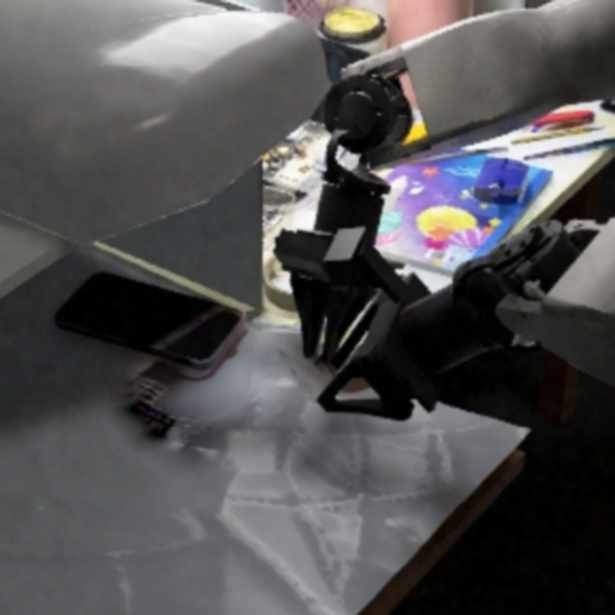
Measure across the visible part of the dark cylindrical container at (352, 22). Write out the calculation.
Real size ≈ 5.9 cm
Opposite edges: (324, 22), (377, 22)
Size in pixels = 377 - 324 = 53 px
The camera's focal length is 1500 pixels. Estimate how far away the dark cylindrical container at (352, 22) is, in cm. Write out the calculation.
Distance from the camera = focal length * real size / size in pixels = 1500 * 5.9 / 53 = 167.0 cm
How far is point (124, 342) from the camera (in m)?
1.342
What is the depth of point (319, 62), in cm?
122.6
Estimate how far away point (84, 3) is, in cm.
119.9
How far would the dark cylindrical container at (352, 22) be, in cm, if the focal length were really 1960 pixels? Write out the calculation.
Distance from the camera = focal length * real size / size in pixels = 1960 * 5.9 / 53 = 218.2 cm
